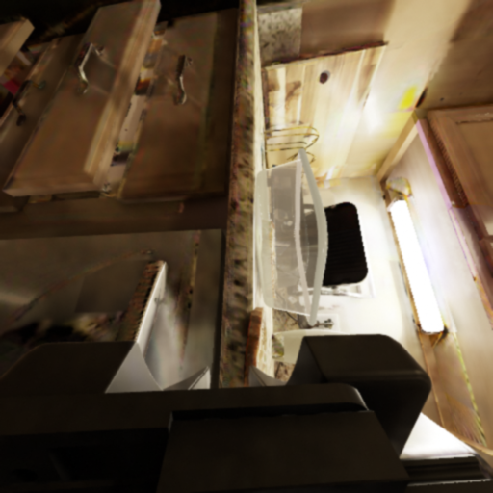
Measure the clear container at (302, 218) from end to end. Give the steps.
Actual size ~ 17.1 cm
Opposite edges: (291, 161), (291, 311)
Size in the image = 311 - 161 = 150 px
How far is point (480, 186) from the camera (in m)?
0.572
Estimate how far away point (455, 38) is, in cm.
55.6
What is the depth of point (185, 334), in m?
0.230
